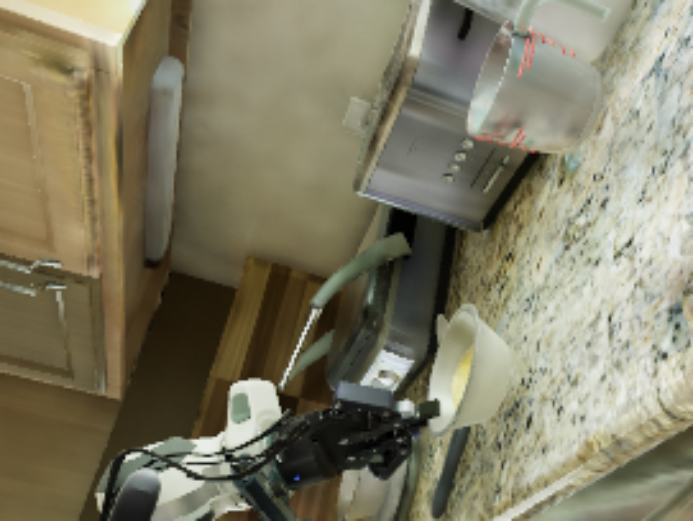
The depth at the measuring cup seen at [522, 113] is 0.73 m.
The depth at point [170, 277] is 1.68 m.
The depth at point [90, 113] is 0.86 m.
The depth at point [277, 463] is 0.78 m.
The depth at point [172, 243] is 1.61 m.
The depth at point [218, 261] is 1.63 m.
Relative to the camera, point [34, 325] sits at a depth of 1.30 m.
